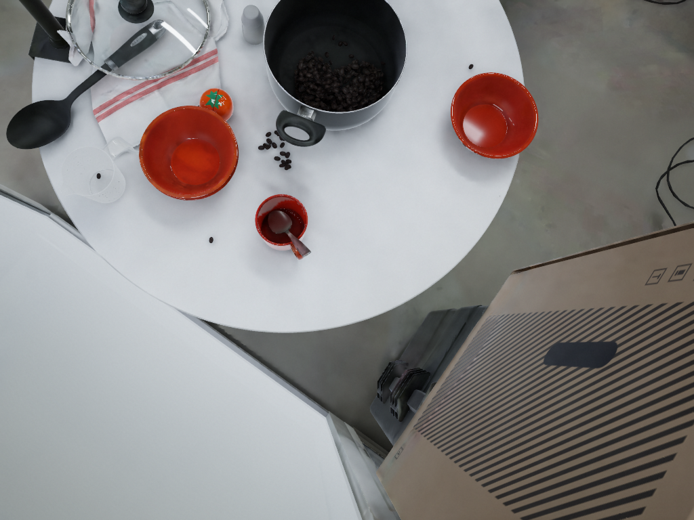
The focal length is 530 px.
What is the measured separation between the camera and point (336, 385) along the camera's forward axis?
164.6 cm

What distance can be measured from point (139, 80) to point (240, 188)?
0.826ft

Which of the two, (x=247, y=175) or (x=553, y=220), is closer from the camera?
(x=247, y=175)

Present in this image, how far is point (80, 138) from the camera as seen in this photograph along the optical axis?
943 millimetres

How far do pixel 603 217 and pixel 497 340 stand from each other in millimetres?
1381

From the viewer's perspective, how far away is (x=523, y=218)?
5.831 ft

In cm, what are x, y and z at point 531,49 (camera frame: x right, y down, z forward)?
(64.4, -73.7, 186.3)

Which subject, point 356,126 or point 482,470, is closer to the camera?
point 482,470

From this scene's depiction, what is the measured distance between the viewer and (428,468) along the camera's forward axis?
0.564 m

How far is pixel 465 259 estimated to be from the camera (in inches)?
68.47

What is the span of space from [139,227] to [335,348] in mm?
866

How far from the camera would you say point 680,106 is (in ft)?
6.201

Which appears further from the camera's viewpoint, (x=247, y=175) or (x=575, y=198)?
(x=575, y=198)

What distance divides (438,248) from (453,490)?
0.551 meters

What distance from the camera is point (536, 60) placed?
73.20 inches

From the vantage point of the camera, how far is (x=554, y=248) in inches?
69.83

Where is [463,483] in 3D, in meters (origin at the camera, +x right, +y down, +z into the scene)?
(0.103, 0.199, 0.473)
